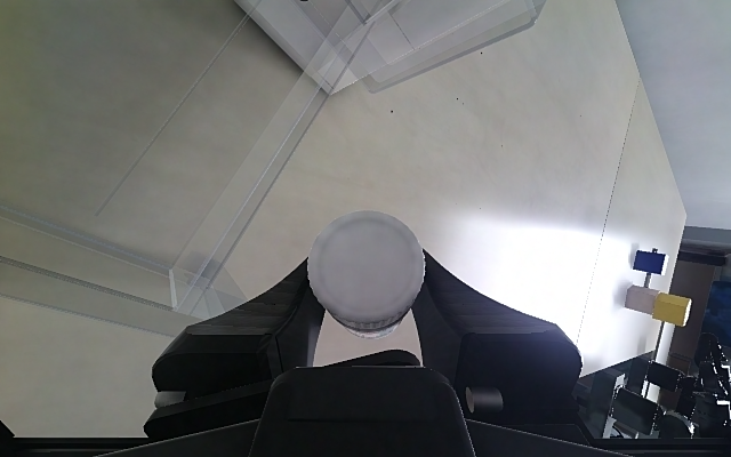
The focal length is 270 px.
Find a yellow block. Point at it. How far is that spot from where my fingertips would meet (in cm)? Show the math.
Where the fingertips would meet: at (368, 266), depth: about 12.5 cm
Yellow block: at (671, 309), depth: about 74.9 cm
Forward = object depth - fingertip depth = 74.9 - 12.5 = 62.4 cm
Right of the fingertips: about 83.8 cm
Down from the fingertips: about 20.4 cm
Straight-line distance = sqrt(forward^2 + right^2 + down^2) = sqrt(62.4^2 + 83.8^2 + 20.4^2) = 106.5 cm
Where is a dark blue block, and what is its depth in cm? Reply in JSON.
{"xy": [650, 264], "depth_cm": 79.6}
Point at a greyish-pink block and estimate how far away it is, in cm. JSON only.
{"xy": [635, 296], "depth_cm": 80.7}
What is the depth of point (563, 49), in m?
0.381
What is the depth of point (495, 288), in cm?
36.2
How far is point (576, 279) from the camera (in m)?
0.543
